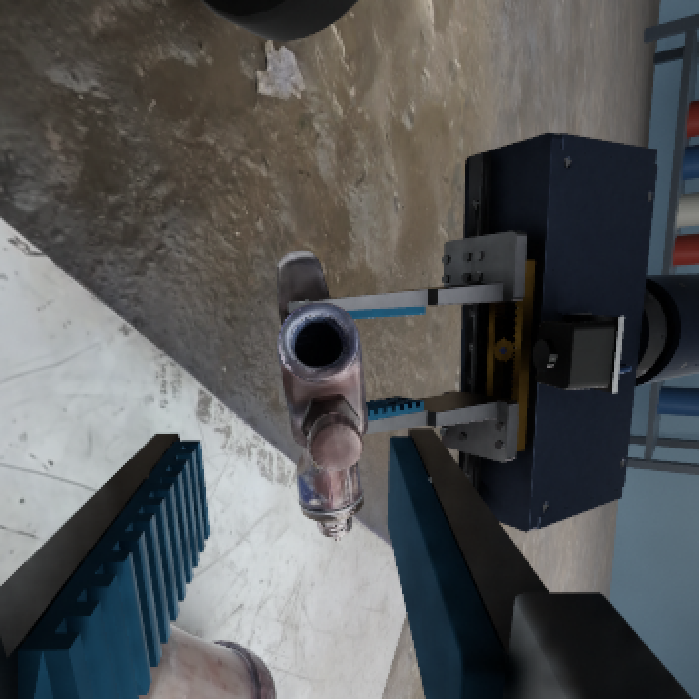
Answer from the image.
1. what is distance between the spot at pixel (529, 399) and the reddish metal fitting @ (331, 442)
I need it in millimeters.
146
2. I'd like to know how much farther the small white scrap @ (284, 70) is than the reddish metal fitting @ (331, 442) from where the camera is. I need it in millimeters.
392
3. Give me the range from the camera to the spot at pixel (38, 486). I need it in millimeters.
302
4. What's nearer the camera in this picture, the spot at pixel (393, 614) or the spot at pixel (341, 650)?
spot at pixel (341, 650)
5. is the spot at pixel (238, 139) nearer to camera compared to the spot at pixel (349, 52)
(yes/no)
yes
6. Judging by depth only, is the spot at pixel (529, 399) nearer to the viewer than the spot at pixel (268, 18)? (yes/no)
yes
